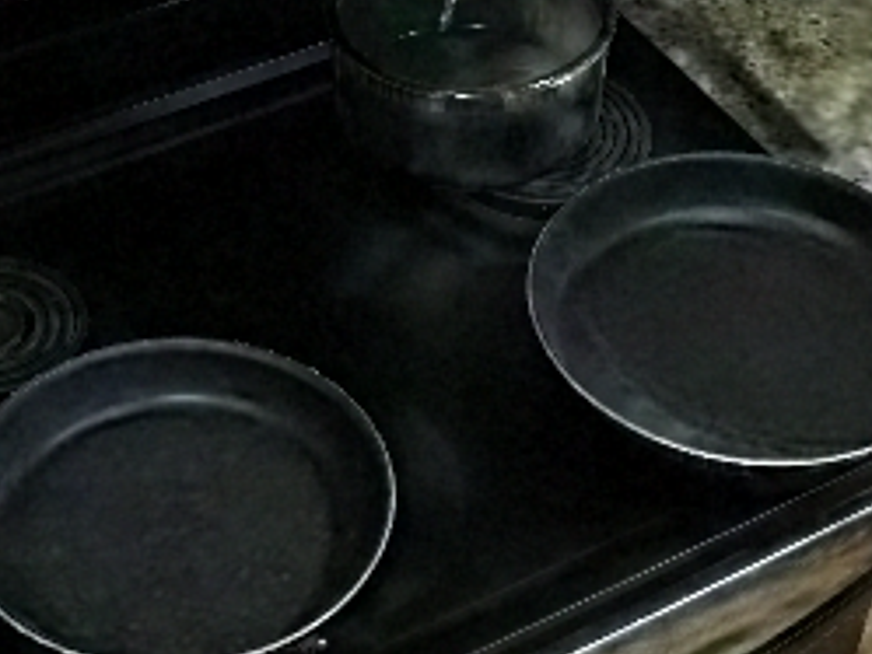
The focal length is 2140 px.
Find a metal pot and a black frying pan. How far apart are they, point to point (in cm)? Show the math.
Metal pot: at (513, 138), depth ~ 157.8 cm
Black frying pan: at (716, 281), depth ~ 157.1 cm
Gap in the image plane ~ 18.3 cm
Depth gap = 157.8 - 157.1 = 0.7 cm
Distance = sqrt(gap in the image plane**2 + depth gap**2) = sqrt(18.3**2 + 0.7**2) = 18.3 cm
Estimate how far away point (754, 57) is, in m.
1.851
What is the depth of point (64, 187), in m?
1.611
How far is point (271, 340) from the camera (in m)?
1.528
